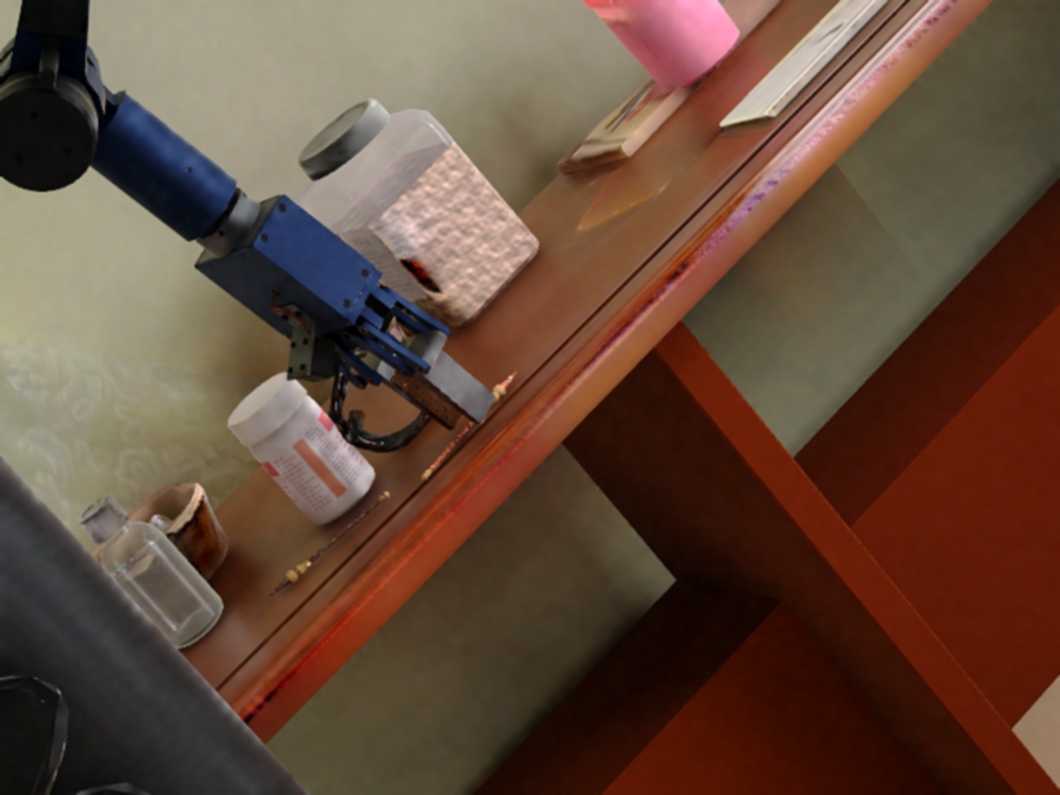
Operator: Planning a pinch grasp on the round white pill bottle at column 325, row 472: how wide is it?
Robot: 0.05 metres
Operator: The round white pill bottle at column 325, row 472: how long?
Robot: 0.07 metres
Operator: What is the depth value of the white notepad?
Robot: 1.92 metres
